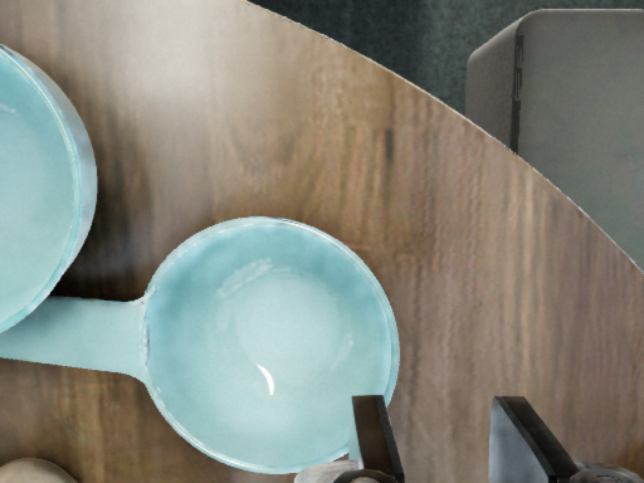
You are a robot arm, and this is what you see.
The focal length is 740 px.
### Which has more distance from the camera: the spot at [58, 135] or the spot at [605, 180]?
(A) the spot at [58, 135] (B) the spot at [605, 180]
(B)

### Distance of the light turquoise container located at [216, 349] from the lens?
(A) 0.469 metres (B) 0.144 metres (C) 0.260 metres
(C)

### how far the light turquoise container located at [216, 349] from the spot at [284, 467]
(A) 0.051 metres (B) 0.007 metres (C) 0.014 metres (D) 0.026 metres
(A)

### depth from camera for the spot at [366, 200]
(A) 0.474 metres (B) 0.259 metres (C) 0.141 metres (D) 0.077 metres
(B)

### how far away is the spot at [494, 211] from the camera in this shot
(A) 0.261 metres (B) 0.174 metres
(A)

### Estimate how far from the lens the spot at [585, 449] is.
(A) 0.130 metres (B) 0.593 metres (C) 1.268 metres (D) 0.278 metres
(D)

